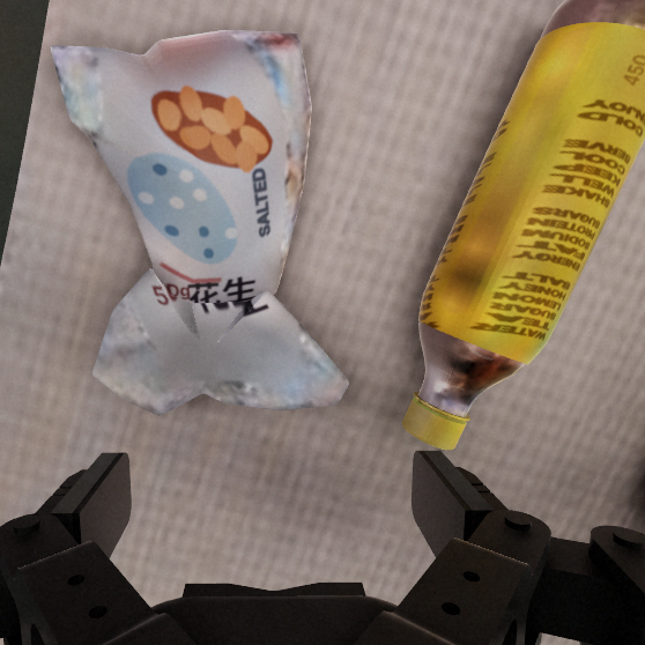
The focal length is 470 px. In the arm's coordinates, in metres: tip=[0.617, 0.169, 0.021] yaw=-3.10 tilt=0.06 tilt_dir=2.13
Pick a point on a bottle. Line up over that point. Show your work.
Bottle: pixel (546, 171)
Spot straight below the gripper: (264, 389)
Gap right in the picture ≈ 0.114 m
Gap up in the picture ≈ 0.097 m
Picture right, in the arm's axes = (cos(yaw), sin(yaw)) = (cos(-3.10), sin(-3.10)) = (-0.999, -0.042)
Picture up, in the arm's axes = (-sin(yaw), cos(yaw)) = (0.042, -0.999)
Move = gap right · picture right + gap up · picture up = 0.114 · (-0.999, -0.042) + 0.097 · (0.042, -0.999) = (-0.110, -0.102) m
Goal = tip + move = (0.617, 0.169) + (-0.110, -0.102) = (0.507, 0.067) m
Length of the move = √((-0.110)² + (-0.102)²) = 0.150 m
Lined up before the move (within 0.02 m)? 0.150 ≥ 0.02, so no
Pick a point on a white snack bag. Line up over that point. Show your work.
White snack bag: pixel (191, 112)
Spot straight below the gripper: (264, 389)
Gap right in the picture ≈ -0.031 m
Gap up in the picture ≈ 0.125 m
Picture right, in the arm's axes = (cos(yaw), sin(yaw)) = (cos(-3.10), sin(-3.10)) = (-0.999, -0.042)
Picture up, in the arm's axes = (-sin(yaw), cos(yaw)) = (0.042, -0.999)
Move = gap right · picture right + gap up · picture up = -0.031 · (-0.999, -0.042) + 0.125 · (0.042, -0.999) = (0.036, -0.124) m
Goal = tip + move = (0.617, 0.169) + (0.036, -0.124) = (0.653, 0.045) m
Length of the move = √(0.036² + (-0.124)²) = 0.129 m
Lined up before the move (within 0.02 m)? 0.129 ≥ 0.02, so no
